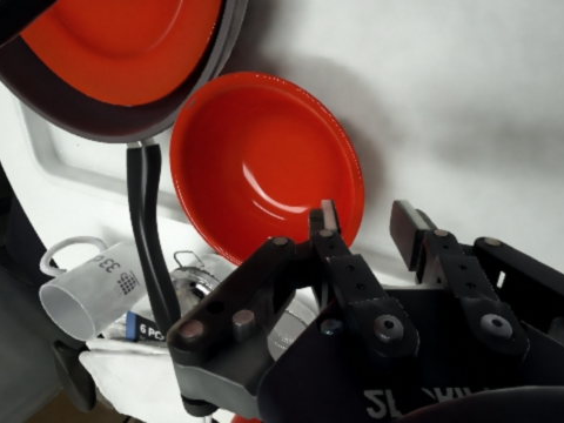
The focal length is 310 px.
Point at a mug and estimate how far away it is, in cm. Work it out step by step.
Location: (121, 282)
Endpoints: (61, 241), (120, 315)
Size in pixels = √((120 − 61)² + (315 − 241)²) = 95 px
True size ≈ 11.9 cm
Distance from the camera = focal length × true size ÷ size in pixels = 310 × 11.9 ÷ 95 = 38.8 cm
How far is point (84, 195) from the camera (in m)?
0.410
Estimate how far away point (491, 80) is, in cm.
20.7
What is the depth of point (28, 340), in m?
1.002
